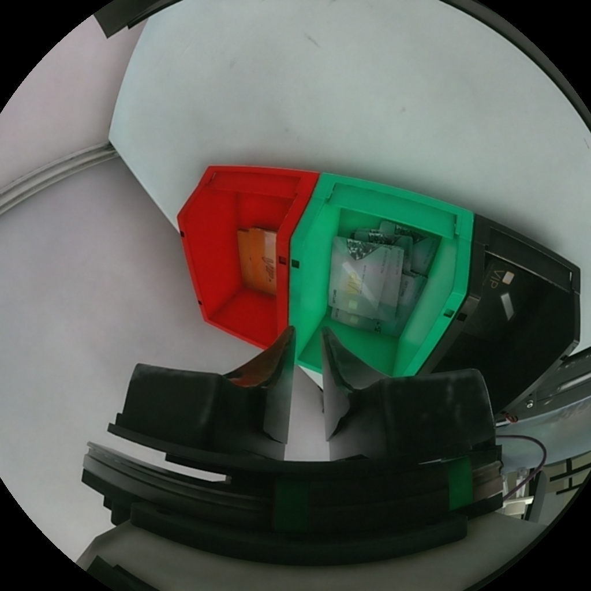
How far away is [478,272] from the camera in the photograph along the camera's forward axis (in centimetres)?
12.2

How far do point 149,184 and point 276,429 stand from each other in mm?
397

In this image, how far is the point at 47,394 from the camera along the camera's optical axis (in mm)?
173

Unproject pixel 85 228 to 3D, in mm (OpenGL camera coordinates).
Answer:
(-351, 112, -278)

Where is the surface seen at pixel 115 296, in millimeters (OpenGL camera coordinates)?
(-274, -1, -291)

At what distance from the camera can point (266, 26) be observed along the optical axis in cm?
11.8

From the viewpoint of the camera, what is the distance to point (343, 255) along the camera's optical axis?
218 millimetres

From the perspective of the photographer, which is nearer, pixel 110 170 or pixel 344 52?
pixel 344 52

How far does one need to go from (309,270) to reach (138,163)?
350mm

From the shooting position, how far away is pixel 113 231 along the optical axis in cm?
31.4

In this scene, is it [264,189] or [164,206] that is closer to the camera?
[264,189]

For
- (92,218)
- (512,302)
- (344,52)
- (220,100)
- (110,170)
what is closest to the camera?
(344,52)

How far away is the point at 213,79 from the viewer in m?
0.171

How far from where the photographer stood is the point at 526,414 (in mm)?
222

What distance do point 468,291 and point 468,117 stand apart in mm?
135

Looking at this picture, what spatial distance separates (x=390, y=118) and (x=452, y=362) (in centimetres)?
26.3

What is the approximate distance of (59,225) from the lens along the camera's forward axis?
244 mm
